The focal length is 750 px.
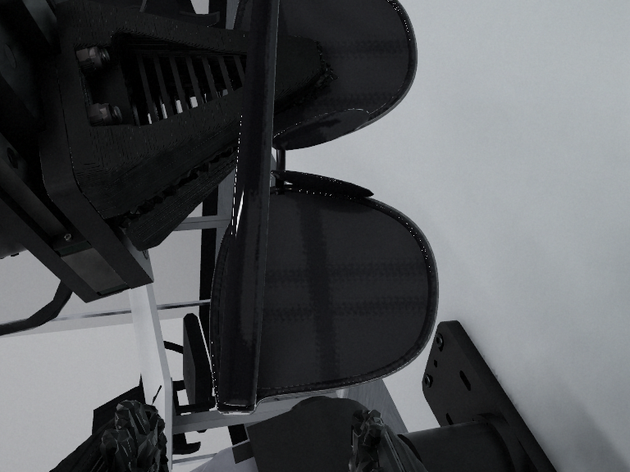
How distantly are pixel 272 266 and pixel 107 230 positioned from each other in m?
0.05

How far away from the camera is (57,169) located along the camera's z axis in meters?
0.20

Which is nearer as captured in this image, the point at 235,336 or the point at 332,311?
the point at 235,336

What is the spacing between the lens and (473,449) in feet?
1.36

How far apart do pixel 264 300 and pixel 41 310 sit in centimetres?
17.3

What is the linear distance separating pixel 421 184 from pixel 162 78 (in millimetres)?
331

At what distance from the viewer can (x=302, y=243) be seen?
0.666ft

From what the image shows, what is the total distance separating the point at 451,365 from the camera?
490 millimetres

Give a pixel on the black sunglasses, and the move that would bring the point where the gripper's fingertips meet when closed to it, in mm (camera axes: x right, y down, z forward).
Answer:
(366, 294), offset (21, -13, 96)

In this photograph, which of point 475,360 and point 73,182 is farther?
point 475,360

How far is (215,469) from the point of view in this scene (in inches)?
15.36

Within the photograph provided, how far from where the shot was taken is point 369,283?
0.19 meters

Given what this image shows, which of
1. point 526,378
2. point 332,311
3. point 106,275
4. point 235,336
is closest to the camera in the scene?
point 235,336

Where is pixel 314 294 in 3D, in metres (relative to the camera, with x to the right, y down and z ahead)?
(0.000, 0.015, 0.194)

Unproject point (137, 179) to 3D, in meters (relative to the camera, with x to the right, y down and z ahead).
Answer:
(-0.049, -0.015, 0.205)

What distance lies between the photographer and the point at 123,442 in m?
0.08

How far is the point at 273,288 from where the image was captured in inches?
7.70

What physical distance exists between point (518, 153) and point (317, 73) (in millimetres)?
219
